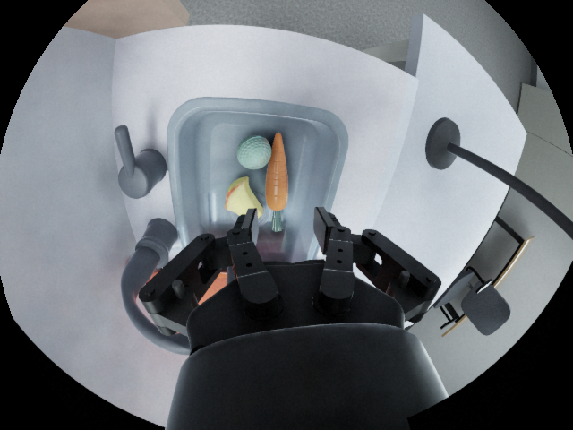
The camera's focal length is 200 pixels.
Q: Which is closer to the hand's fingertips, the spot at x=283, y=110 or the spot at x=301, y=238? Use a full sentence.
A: The hand is nearer to either the spot at x=283, y=110 or the spot at x=301, y=238, and that one is the spot at x=283, y=110.
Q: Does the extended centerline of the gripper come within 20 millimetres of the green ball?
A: nope
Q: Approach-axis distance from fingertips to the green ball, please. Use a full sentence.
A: The remaining forward travel before the fingers are even with the green ball is 74 millimetres.
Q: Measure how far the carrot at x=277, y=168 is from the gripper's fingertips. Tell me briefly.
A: Distance from the fingertips to the carrot: 98 millimetres.
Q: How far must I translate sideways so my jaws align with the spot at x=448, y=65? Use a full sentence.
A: Relative to the jaws, the side-to-side position of the spot at x=448, y=65 is 218 millimetres right.
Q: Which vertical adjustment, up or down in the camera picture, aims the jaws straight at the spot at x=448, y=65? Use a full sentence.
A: In the camera picture, the vertical way to aim at the spot at x=448, y=65 is up.
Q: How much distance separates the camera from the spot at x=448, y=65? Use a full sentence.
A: The spot at x=448, y=65 lies at roughly 152 millimetres from the camera.
